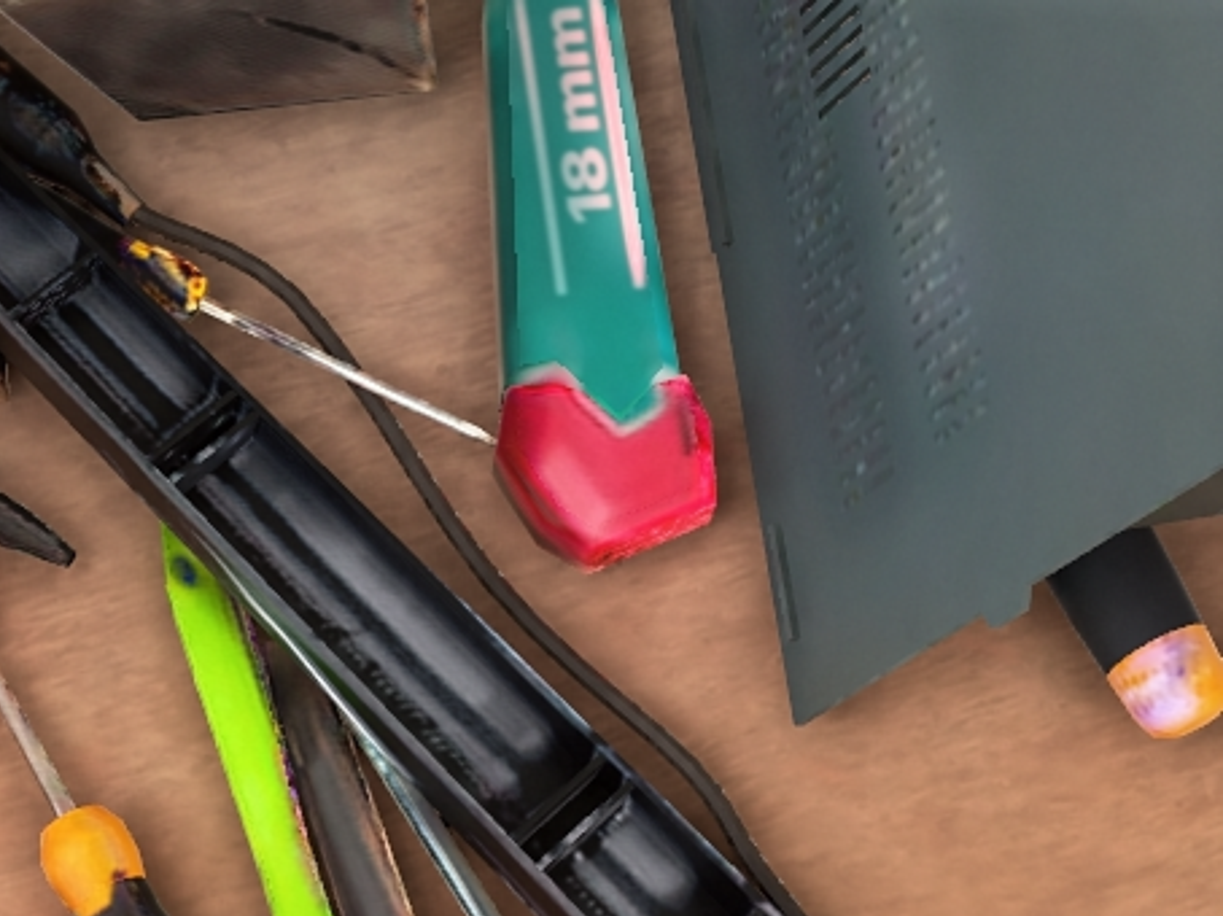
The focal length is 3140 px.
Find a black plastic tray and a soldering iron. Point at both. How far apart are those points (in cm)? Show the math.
Black plastic tray: at (537, 779), depth ~ 61.6 cm
Soldering iron: at (36, 119), depth ~ 65.6 cm
Offset across the image ~ 17.1 cm
Depth offset = 65.6 - 61.6 = 4.0 cm
Total distance = sqrt(offset across the image**2 + depth offset**2) = sqrt(17.1**2 + 4.0**2) = 17.6 cm
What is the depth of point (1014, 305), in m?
0.577
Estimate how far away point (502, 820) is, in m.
0.612
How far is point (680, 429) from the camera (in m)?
0.633
